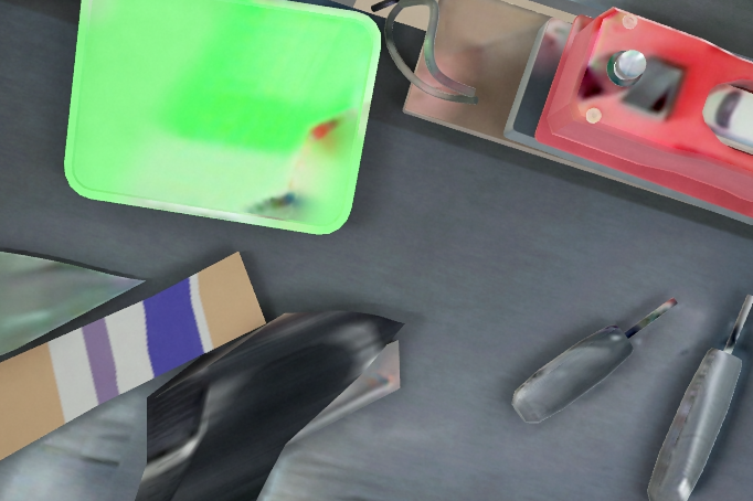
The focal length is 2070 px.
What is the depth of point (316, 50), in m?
0.816
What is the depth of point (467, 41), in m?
0.840
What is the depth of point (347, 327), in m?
0.817
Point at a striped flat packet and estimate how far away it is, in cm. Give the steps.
Pixel: (95, 360)
Edges: (52, 340), (89, 409)
Apparent span = sqrt((89 - 52)^2 + (409 - 340)^2) = 78 px
Real span: about 3.1 cm
Distance = focal length * real span / apparent span = 2070 * 3.1 / 78 = 82.3 cm
